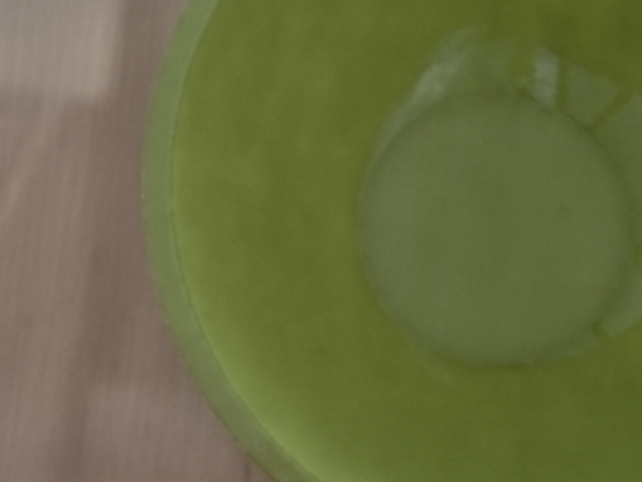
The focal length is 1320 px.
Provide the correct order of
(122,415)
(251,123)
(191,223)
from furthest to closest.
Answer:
(122,415)
(251,123)
(191,223)

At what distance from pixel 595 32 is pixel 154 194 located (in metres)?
0.144

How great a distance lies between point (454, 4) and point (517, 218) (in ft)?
0.209

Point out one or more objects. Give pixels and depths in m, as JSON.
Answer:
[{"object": "green bowl", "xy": [492, 309], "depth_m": 0.381}]

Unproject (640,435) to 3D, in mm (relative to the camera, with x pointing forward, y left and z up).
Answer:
(350, -86, -52)

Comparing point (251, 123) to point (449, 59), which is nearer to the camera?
point (251, 123)

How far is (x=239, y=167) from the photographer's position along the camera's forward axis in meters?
0.350

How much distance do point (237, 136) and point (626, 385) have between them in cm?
12.8

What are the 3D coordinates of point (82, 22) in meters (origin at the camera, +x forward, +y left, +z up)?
(0.394, 0.070, 0.064)

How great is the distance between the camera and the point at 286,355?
13.69 inches

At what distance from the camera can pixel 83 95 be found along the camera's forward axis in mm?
391

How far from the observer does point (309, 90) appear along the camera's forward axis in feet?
1.203

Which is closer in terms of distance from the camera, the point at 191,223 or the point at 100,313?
the point at 191,223

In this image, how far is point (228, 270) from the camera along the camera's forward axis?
13.36 inches

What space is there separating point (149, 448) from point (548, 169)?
0.141 meters

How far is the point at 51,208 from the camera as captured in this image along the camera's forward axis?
38.6cm

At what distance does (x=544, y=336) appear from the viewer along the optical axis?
380 millimetres

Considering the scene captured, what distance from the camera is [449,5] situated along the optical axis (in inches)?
14.71
